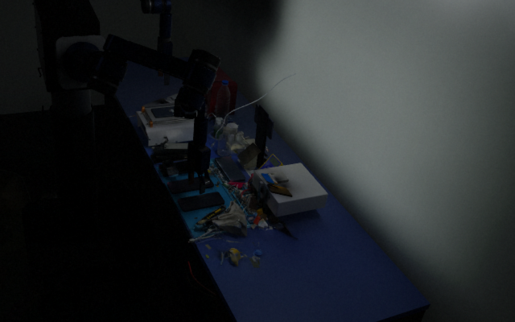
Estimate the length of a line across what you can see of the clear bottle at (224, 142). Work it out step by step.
Actual size ≈ 9.4 cm
Edge pixels: (223, 156), (225, 135)
Size in the image = √((225 − 223)² + (156 − 135)²) = 21 px
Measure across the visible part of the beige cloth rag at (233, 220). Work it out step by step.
Actual size ≈ 11.4 cm
Edge pixels: (224, 212), (246, 233)
Size in the image = √((246 − 224)² + (233 − 212)²) = 30 px
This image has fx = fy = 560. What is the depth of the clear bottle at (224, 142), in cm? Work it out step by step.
Distance = focal length × actual size ÷ size in the image = 560 × 9.4 ÷ 21 = 250.7 cm
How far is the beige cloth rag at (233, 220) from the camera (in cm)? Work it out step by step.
Distance = focal length × actual size ÷ size in the image = 560 × 11.4 ÷ 30 = 212.8 cm
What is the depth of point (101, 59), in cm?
159.5
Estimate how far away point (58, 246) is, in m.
2.33
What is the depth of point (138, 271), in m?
2.40
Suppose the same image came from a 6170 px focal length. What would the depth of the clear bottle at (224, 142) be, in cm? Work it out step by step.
Distance = focal length × actual size ÷ size in the image = 6170 × 9.4 ÷ 21 = 2761.8 cm
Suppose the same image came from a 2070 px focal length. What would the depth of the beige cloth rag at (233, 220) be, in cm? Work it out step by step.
Distance = focal length × actual size ÷ size in the image = 2070 × 11.4 ÷ 30 = 786.6 cm
